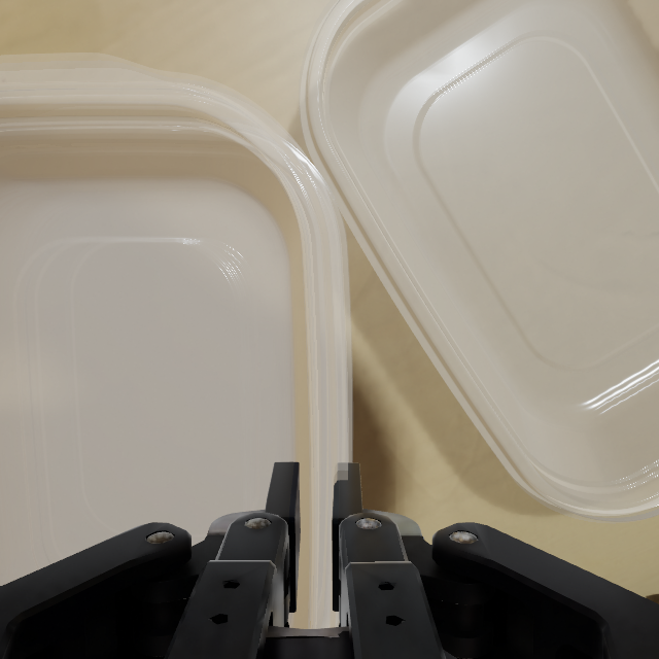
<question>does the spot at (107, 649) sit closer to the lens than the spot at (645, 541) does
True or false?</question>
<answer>True</answer>
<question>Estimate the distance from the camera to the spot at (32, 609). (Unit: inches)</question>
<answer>Estimated at 4.0 inches.</answer>
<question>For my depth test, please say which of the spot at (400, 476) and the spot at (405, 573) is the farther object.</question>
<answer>That would be the spot at (400, 476).</answer>
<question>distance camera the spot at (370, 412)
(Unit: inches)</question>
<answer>11.0 inches, roughly.</answer>
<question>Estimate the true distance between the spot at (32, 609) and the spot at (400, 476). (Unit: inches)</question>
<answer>Close to 7.8 inches.</answer>
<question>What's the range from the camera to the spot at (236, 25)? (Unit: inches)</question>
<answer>Depth: 10.1 inches.</answer>
